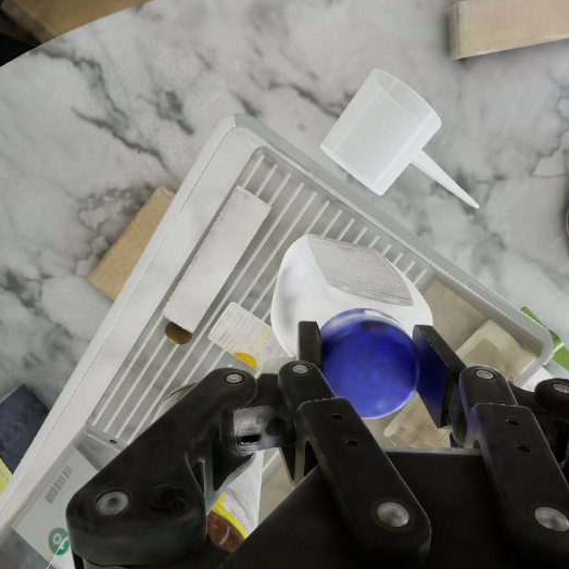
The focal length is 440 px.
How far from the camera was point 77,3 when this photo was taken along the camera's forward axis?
0.906 m

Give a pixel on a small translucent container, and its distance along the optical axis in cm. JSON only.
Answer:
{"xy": [389, 130], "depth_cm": 22.3}

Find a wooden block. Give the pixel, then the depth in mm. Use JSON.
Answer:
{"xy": [502, 26], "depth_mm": 237}

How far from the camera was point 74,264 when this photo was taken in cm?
29.0

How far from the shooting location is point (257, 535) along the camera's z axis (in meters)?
0.072

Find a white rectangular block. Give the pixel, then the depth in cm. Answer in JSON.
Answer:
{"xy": [187, 303], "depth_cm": 27.6}

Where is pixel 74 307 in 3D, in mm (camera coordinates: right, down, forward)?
(-144, 16, 299)

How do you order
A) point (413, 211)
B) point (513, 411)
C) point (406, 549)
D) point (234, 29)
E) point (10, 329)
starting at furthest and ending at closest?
1. point (10, 329)
2. point (413, 211)
3. point (234, 29)
4. point (513, 411)
5. point (406, 549)

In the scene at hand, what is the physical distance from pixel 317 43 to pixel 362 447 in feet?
0.780

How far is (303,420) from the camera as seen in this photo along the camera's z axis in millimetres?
98

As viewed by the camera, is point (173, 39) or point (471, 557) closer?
point (471, 557)

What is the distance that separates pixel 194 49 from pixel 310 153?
0.286ft

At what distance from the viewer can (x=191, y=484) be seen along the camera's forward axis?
0.080 metres

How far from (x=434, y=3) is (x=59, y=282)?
283 millimetres

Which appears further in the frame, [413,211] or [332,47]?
[413,211]

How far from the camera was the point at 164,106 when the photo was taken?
26.3cm

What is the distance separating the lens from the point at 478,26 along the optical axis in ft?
0.777

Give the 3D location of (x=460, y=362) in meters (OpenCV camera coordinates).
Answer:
(0.055, 0.024, 0.136)

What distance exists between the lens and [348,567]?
0.218 ft

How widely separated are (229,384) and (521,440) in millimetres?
68
